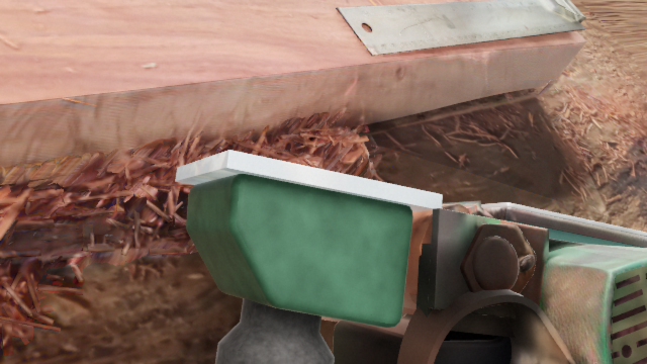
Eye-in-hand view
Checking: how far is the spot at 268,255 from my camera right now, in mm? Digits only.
269
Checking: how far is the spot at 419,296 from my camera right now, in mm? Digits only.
293
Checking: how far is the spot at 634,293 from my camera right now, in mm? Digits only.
279
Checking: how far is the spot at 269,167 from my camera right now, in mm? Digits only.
266
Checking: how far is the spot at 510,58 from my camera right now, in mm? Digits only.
597
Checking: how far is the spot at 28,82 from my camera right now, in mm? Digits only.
281
